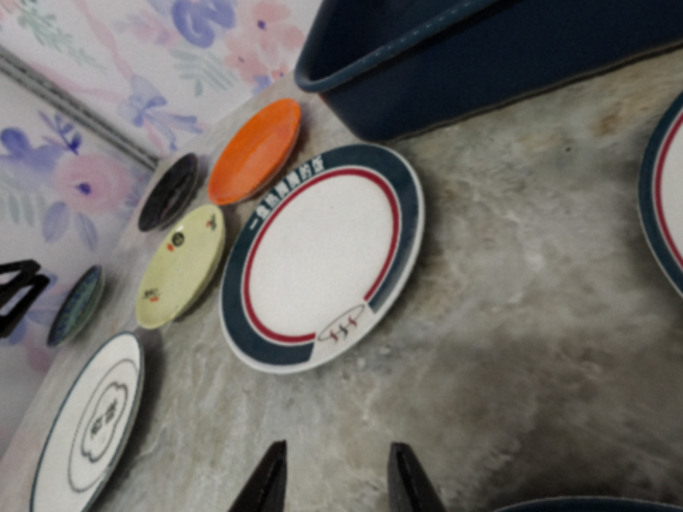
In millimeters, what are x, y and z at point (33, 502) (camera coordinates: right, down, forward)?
(-293, 236, 259)

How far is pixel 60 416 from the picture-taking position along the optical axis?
0.315m

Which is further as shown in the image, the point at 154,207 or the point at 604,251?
the point at 154,207

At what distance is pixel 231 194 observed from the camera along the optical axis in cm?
35.5

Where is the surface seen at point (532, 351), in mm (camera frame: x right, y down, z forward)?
(80, 41, 123)

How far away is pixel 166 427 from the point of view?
0.231 meters

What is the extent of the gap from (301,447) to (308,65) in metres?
0.255

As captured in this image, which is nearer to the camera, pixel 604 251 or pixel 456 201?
pixel 604 251

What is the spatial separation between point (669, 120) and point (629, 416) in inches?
4.40

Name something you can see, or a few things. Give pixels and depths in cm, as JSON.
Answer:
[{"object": "black plate", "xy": [171, 184], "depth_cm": 52.1}, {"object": "blue patterned plate", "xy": [74, 309], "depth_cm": 52.3}, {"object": "yellow plate", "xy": [166, 297], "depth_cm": 33.2}, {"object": "white plate", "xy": [98, 422], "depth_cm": 28.4}, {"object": "orange plate", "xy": [246, 173], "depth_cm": 36.3}]

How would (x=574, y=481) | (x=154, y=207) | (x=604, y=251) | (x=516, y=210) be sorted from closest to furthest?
(x=574, y=481)
(x=604, y=251)
(x=516, y=210)
(x=154, y=207)

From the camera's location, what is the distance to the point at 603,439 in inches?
3.94

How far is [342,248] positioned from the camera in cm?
20.6

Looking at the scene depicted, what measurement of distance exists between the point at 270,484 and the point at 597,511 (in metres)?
0.092

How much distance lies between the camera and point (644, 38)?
14.1 centimetres

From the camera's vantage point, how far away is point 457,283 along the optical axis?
15.5 centimetres

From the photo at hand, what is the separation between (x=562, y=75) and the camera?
0.527 ft

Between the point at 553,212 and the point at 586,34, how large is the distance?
0.263 feet
